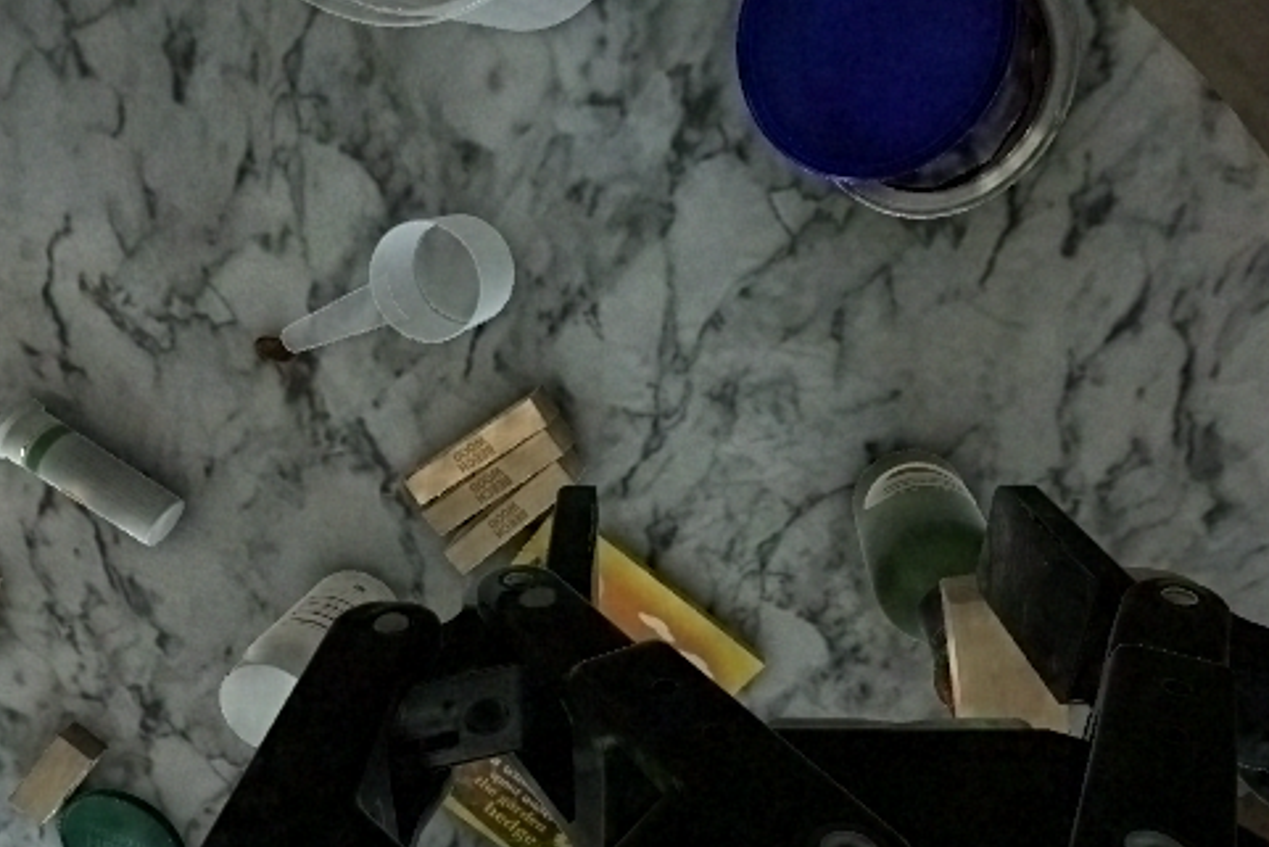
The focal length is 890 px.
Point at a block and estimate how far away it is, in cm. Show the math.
Position in the image: (484, 529)
Endpoints: (451, 560), (580, 457)
Apparent size = √((580 − 451)² + (560 − 457)²) = 165 px
True size ≈ 7.9 cm
Depth = focal length × true size ÷ apparent size = 890 × 7.9 ÷ 165 = 42.6 cm
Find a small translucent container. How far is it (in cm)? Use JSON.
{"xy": [415, 273], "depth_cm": 40.2}
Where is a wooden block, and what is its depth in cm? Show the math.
Position in the image: (428, 473)
Endpoints: (411, 492), (551, 401)
Apparent size = √((551 − 411)² + (492 − 401)²) = 167 px
True size ≈ 7.8 cm
Depth = focal length × true size ÷ apparent size = 890 × 7.8 ÷ 167 = 41.6 cm
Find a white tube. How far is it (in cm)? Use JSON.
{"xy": [69, 476], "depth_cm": 44.0}
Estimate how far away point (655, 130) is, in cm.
36.4
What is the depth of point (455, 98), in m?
0.372
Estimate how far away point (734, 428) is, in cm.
40.7
